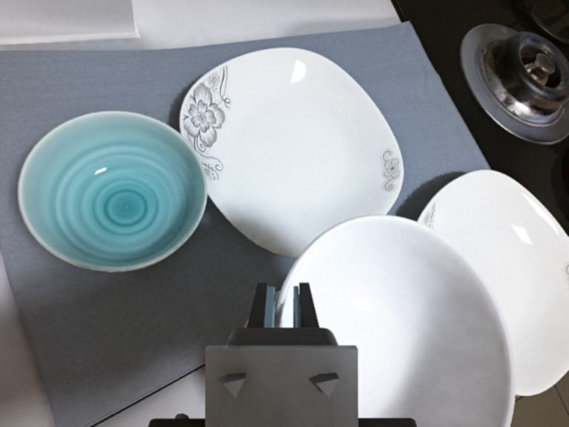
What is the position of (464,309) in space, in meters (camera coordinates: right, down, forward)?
(0.096, 0.051, 0.188)

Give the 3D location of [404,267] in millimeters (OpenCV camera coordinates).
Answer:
(69, 31, 203)

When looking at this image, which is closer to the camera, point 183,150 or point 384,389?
point 384,389

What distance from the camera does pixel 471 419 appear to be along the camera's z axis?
0.166m

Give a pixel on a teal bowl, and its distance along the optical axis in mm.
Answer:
[92, 207], 280 mm

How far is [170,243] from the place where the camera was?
27.4cm

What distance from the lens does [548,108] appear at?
481mm

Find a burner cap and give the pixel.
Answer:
(543, 61)

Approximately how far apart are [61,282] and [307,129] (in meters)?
0.262

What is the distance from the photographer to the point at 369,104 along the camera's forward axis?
0.379 m

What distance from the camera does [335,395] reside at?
6.2 centimetres

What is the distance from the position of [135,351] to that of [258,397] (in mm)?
242

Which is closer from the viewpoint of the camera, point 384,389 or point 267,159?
point 384,389

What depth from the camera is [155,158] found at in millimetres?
297

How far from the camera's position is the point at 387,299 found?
212 mm

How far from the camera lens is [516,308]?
38.0 centimetres

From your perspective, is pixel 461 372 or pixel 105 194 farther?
pixel 105 194

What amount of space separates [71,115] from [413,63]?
1.323ft

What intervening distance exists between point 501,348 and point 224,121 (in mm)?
280
